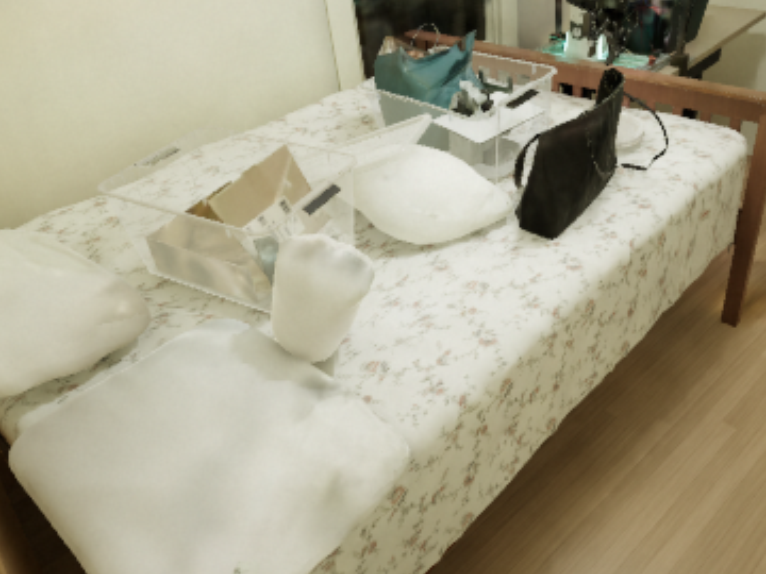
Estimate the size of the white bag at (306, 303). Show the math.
Real span ≈ 25.1 cm
Endpoints: (284, 348), (337, 242)
Apparent span = √((337 − 284)² + (348 − 242)²) = 119 px
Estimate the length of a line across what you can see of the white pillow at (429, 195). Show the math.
Real span ≈ 31.2 cm
Endpoints: (372, 223), (476, 173)
Apparent span = √((476 − 372)² + (223 − 173)²) = 115 px
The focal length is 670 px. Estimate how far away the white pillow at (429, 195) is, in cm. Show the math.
Distance = focal length × real span / apparent span = 670 × 31.2 / 115 = 181.8 cm
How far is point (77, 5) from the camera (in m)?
2.102
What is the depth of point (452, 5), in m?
3.239
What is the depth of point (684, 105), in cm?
229.7
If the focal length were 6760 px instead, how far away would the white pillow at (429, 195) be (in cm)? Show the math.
Distance = focal length × real span / apparent span = 6760 × 31.2 / 115 = 1834.0 cm
